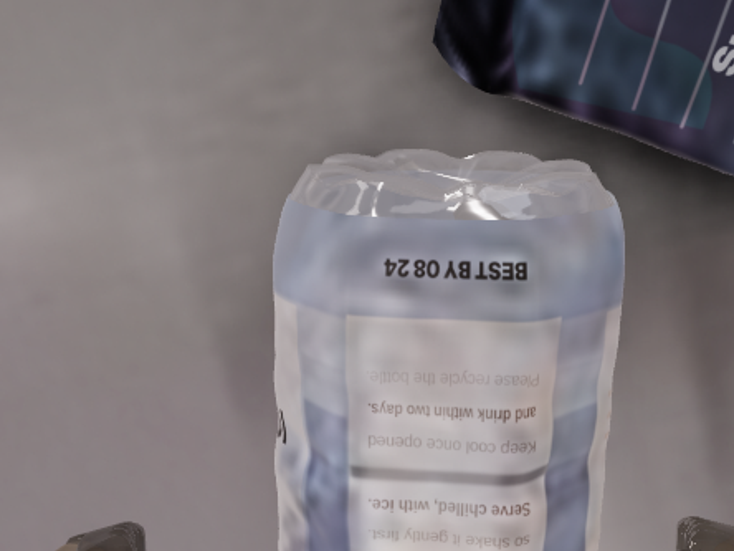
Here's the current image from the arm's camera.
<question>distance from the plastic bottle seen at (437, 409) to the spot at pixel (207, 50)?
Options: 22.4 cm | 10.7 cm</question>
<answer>10.7 cm</answer>
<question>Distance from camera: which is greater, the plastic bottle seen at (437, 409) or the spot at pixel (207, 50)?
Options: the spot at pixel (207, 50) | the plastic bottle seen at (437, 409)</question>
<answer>the spot at pixel (207, 50)</answer>
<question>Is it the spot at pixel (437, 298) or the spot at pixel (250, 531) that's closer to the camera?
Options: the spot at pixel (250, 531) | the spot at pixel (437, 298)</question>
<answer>the spot at pixel (437, 298)</answer>
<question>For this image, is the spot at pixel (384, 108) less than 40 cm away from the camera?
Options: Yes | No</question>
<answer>Yes</answer>
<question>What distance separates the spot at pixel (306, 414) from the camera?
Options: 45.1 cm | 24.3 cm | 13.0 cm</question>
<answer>13.0 cm</answer>
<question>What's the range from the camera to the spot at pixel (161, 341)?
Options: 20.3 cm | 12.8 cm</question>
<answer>20.3 cm</answer>
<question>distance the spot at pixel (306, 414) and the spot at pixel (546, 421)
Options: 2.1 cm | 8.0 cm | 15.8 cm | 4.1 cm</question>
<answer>4.1 cm</answer>
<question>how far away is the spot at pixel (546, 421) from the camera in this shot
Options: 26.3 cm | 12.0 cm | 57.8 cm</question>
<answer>12.0 cm</answer>
